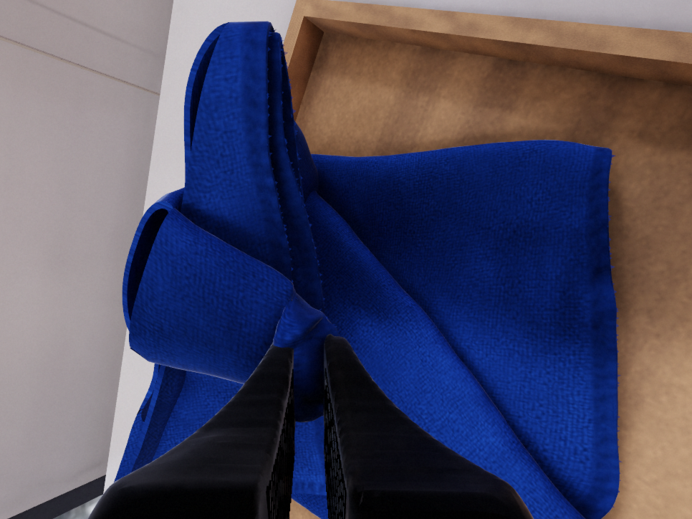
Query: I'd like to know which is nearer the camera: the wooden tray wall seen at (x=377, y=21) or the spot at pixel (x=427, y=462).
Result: The spot at pixel (x=427, y=462), it seems.
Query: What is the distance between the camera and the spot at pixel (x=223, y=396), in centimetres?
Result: 14.5 centimetres, roughly.
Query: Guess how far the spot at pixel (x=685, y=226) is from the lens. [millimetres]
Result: It's about 131 millimetres away.
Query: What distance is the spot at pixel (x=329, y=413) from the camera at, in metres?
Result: Approximately 0.086 metres.
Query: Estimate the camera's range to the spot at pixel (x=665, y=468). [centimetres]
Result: Approximately 13.5 centimetres.
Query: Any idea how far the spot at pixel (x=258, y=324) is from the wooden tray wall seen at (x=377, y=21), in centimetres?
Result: The distance is about 13.6 centimetres.
